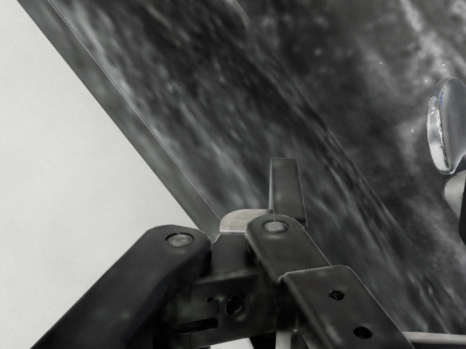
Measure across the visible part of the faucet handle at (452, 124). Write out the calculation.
Real size ≈ 2.5 cm
Edges: (442, 78), (461, 159)
Size in pixels = √((461 - 442)² + (159 - 78)²) = 83 px
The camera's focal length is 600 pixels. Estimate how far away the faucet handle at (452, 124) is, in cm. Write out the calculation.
Distance from the camera = focal length × real size / size in pixels = 600 × 2.5 / 83 = 18.1 cm
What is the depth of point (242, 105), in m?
0.27
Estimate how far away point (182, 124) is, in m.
0.23
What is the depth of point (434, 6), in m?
0.26
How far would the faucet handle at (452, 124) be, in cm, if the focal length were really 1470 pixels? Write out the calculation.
Distance from the camera = focal length × real size / size in pixels = 1470 × 2.5 / 83 = 44.3 cm
